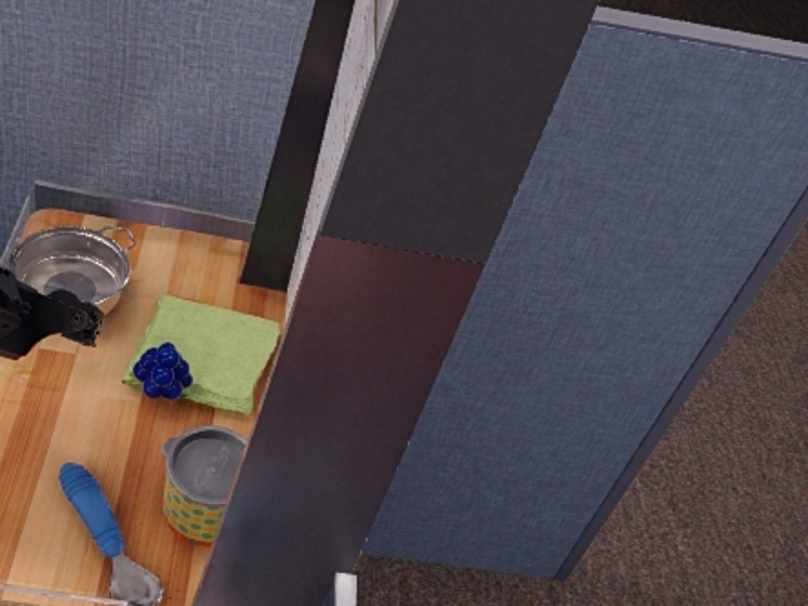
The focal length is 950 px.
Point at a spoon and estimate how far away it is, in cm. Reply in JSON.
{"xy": [80, 494], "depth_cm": 66.8}
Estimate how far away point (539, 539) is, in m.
1.26
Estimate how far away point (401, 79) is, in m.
0.33
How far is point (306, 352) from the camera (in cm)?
43.0
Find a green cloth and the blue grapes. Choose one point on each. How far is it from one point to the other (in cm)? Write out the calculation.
Green cloth: pixel (232, 372), depth: about 77.2 cm
Blue grapes: pixel (166, 364), depth: about 72.9 cm
Offset in the image plane: about 4.8 cm
Depth offset = 77.2 - 72.9 = 4.3 cm
Distance = sqrt(offset in the image plane^2 + depth offset^2) = sqrt(4.8^2 + 4.3^2) = 6.4 cm
